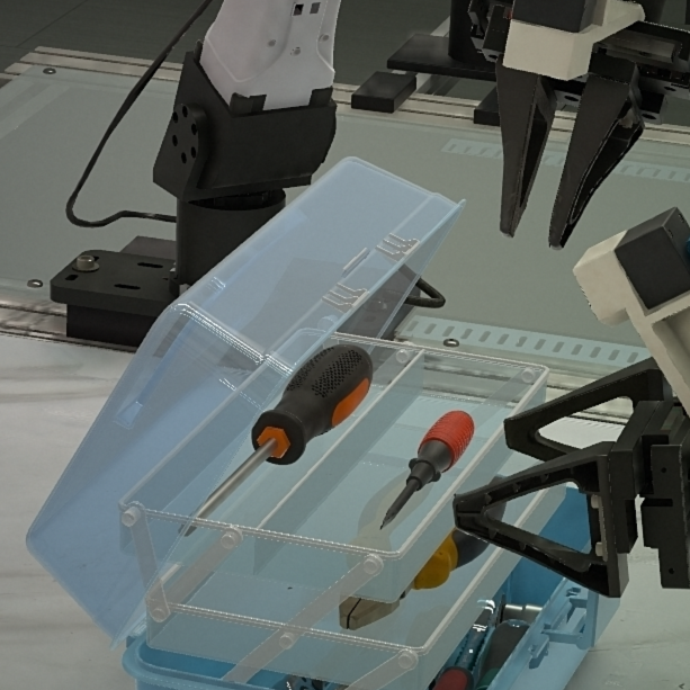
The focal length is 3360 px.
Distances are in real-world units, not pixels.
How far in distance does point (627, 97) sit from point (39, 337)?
57.8cm

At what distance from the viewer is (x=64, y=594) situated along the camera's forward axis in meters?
1.619

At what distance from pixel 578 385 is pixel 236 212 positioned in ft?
0.713

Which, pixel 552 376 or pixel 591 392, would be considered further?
pixel 552 376

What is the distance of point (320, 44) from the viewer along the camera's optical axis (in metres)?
1.834

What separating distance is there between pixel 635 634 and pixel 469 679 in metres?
0.128

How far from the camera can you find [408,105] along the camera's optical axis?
241.1 centimetres

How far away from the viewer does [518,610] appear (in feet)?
5.158

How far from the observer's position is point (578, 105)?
1520 mm

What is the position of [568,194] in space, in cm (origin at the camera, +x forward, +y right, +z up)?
(146.5, 9.8, 6.6)

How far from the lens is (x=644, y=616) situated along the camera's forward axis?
162.4 cm

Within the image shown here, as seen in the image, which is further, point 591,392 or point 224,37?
point 224,37

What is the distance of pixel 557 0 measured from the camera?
138.5 cm

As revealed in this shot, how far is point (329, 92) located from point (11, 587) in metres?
0.379

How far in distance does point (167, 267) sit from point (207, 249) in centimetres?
7.4

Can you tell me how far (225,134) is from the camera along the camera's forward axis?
184.3 cm

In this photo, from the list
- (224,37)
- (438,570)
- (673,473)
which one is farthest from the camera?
(224,37)

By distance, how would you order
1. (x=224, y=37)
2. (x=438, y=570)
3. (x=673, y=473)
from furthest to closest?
(x=224, y=37), (x=438, y=570), (x=673, y=473)

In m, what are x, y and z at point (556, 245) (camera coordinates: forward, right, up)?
(1.472, 0.093, 0.043)

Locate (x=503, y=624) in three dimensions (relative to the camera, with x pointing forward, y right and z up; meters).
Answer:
(1.549, 0.073, -0.129)

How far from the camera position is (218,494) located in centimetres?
141.9

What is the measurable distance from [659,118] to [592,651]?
0.260 m

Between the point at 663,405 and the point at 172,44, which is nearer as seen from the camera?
the point at 663,405
